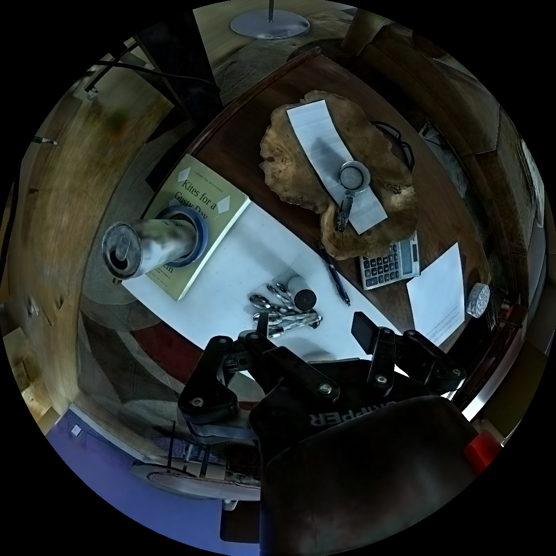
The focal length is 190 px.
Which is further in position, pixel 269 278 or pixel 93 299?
pixel 93 299

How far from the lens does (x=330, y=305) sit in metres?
0.36

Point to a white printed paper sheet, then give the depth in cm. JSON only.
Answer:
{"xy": [440, 308], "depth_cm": 38.7}

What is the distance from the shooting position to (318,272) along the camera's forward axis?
343 millimetres

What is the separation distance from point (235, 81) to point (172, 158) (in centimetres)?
49.8

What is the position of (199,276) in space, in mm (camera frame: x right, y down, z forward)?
(-142, -2, 332)

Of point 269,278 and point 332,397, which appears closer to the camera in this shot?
point 332,397

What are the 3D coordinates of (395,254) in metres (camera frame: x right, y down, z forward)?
(0.226, -0.046, 0.326)

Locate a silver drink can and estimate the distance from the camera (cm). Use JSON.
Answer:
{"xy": [155, 246], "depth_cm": 15.5}

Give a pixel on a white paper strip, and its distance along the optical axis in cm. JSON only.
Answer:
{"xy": [327, 147], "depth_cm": 27.6}

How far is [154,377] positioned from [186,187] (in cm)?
107.8

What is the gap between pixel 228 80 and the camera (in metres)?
0.53

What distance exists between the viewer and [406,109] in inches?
22.99

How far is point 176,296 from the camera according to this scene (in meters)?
0.30

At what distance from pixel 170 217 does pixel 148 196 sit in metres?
0.57

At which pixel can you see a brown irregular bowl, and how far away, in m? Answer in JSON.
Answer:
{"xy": [300, 175], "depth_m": 0.277}

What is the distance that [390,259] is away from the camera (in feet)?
1.08

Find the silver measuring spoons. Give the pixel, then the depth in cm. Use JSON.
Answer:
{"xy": [275, 320], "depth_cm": 35.4}

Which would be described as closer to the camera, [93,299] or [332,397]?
[332,397]

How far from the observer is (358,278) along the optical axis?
1.151ft

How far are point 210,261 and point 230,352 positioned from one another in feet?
0.83

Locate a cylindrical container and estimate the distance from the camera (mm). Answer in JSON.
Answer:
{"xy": [302, 289], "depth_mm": 265}

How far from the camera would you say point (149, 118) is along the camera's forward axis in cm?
54.7
